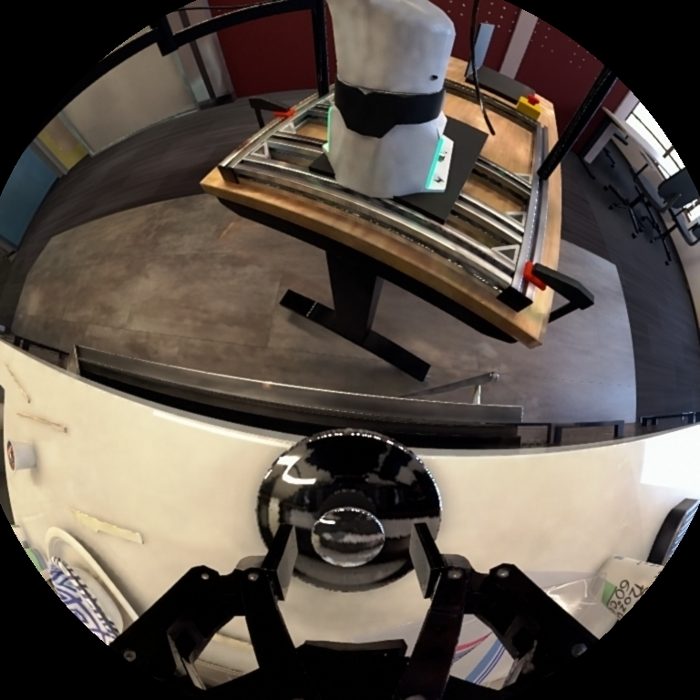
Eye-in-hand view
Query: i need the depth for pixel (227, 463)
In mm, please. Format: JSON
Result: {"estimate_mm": 169}
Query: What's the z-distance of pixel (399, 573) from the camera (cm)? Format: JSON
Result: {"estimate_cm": 14}
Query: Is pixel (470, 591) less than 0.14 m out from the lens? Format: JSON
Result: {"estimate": true}
